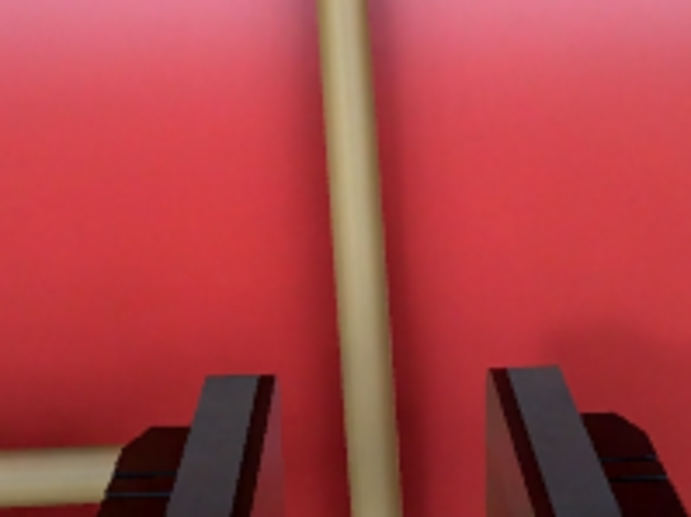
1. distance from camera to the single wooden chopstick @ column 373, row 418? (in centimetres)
about 20.9 centimetres
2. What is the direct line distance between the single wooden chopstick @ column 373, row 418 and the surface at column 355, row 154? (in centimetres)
about 3.4 centimetres
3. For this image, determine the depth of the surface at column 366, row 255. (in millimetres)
about 204 millimetres
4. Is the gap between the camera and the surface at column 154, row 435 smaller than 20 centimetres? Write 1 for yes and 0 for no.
1
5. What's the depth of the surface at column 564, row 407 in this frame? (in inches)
about 5.7 inches
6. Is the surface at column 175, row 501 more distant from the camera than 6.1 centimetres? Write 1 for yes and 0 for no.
1
